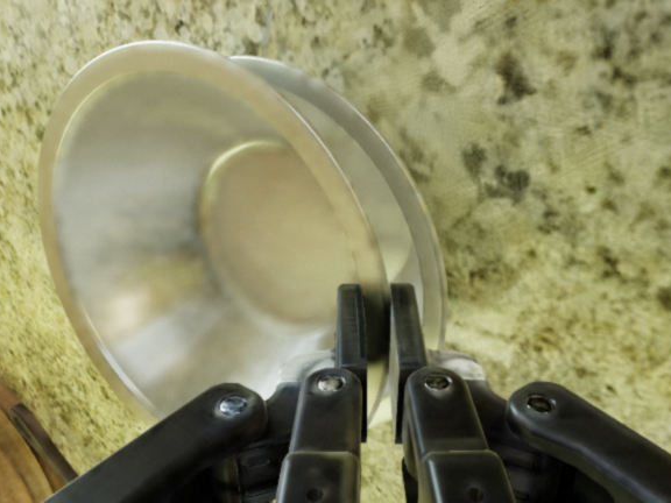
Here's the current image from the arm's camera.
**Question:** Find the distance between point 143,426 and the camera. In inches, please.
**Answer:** 16.9 inches.

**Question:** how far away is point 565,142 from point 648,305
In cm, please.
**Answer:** 5.8 centimeters.

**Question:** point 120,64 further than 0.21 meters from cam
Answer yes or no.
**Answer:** No.

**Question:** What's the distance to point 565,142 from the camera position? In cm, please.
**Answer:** 18.3 centimeters.

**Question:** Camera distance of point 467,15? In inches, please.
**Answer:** 7.3 inches.

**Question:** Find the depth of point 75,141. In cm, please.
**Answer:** 19.7 centimeters.

